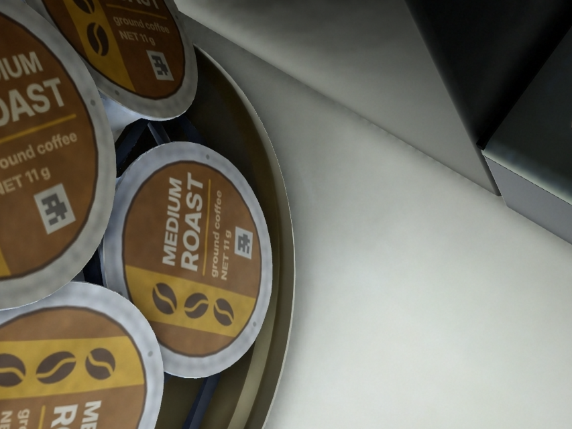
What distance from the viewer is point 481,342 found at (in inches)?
7.55

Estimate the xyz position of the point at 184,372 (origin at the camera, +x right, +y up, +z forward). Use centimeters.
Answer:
(-2.1, -3.3, 16.0)

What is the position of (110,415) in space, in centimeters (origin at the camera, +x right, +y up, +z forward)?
(-3.2, -3.7, 14.2)

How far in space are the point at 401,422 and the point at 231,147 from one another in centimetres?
8.6

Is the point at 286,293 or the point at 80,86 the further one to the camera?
the point at 286,293

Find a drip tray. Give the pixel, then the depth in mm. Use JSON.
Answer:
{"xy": [540, 201], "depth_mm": 171}

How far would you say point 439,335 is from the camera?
196 millimetres

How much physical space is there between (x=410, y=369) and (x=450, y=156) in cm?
5.4

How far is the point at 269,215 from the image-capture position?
0.675 ft

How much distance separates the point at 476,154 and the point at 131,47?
79mm

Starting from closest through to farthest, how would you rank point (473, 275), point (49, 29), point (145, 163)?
point (49, 29) < point (145, 163) < point (473, 275)

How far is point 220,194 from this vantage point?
0.574 feet

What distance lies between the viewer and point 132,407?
0.146 meters

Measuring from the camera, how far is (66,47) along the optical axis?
13.0 cm

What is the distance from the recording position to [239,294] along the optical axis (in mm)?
176

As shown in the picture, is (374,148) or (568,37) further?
(374,148)

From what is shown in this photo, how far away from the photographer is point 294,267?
0.687 ft

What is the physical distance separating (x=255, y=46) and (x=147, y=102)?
87 mm
